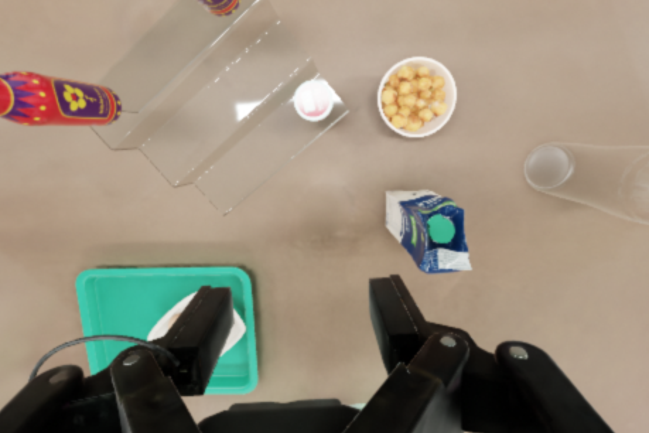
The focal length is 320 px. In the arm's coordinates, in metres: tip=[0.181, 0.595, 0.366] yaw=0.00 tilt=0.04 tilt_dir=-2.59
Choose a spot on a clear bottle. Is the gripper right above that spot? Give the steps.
Clear bottle: pixel (612, 188)
Going straight down, the gripper lands at: (322, 175)
Gap right in the image ≈ 0.345 m
Gap up in the image ≈ -0.007 m
Image right, in the arm's axes = (cos(yaw), sin(yaw)) = (cos(0.00), sin(0.00)) = (1.000, 0.000)
Image up, in the arm's axes = (-sin(yaw), cos(yaw)) = (0.000, 1.000)
Move = gap right · image right + gap up · image up = 0.345 · (1.000, 0.000) + (-0.007) · (0.000, 1.000) = (0.345, -0.007) m
Goal = tip + move = (0.181, 0.595) + (0.345, -0.007) = (0.526, 0.588) m
Distance to move = √(0.345² + (-0.007)²) = 0.345 m
Lined up (within 0.02 m)? 0.345 ≥ 0.02, so no
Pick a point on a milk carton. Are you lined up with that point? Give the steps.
Milk carton: pixel (439, 249)
Going straight down, the gripper lands at: (322, 175)
Gap right in the image ≈ 0.145 m
Gap up in the image ≈ -0.072 m
Image right, in the arm's axes = (cos(yaw), sin(yaw)) = (cos(0.00), sin(0.00)) = (1.000, 0.000)
Image up, in the arm's axes = (-sin(yaw), cos(yaw)) = (0.000, 1.000)
Move = gap right · image right + gap up · image up = 0.145 · (1.000, 0.000) + (-0.072) · (0.000, 1.000) = (0.145, -0.072) m
Goal = tip + move = (0.181, 0.595) + (0.145, -0.072) = (0.326, 0.523) m
Distance to move = √(0.145² + (-0.072)²) = 0.162 m
Lined up (within 0.02 m)? 0.162 ≥ 0.02, so no
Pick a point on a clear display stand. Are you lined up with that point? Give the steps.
Clear display stand: pixel (202, 130)
Going straight down, the gripper lands at: (322, 175)
Gap right in the image ≈ -0.170 m
Gap up in the image ≈ 0.090 m
Image right, in the arm's axes = (cos(yaw), sin(yaw)) = (cos(0.00), sin(0.00)) = (1.000, 0.000)
Image up, in the arm's axes = (-sin(yaw), cos(yaw)) = (0.000, 1.000)
Move = gap right · image right + gap up · image up = -0.170 · (1.000, 0.000) + 0.090 · (0.000, 1.000) = (-0.170, 0.090) m
Goal = tip + move = (0.181, 0.595) + (-0.170, 0.090) = (0.011, 0.685) m
Distance to move = √((-0.170)² + 0.090²) = 0.192 m
Lined up (within 0.02 m)? 0.192 ≥ 0.02, so no
